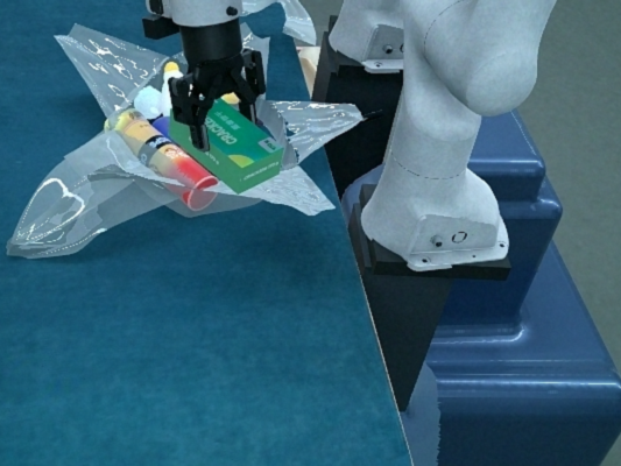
- distance the bag at [131, 169] and the surface at [431, 261]
Use feet.
- 1.5 ft.
- How much further from the lens than the surface at [515, 30] is the surface at [393, 227]? Use feet.
- 0.8 ft.
- Which is the closer of the two, the surface at [196, 50] or the surface at [210, 176]?
- The surface at [196, 50].
- Report the point-to-point distance between the surface at [196, 50] and the surface at [393, 227]. Use feet.
- 1.3 ft.
- camera to the bag at [131, 169] distance pls
Use feet.
- 4.5 ft.
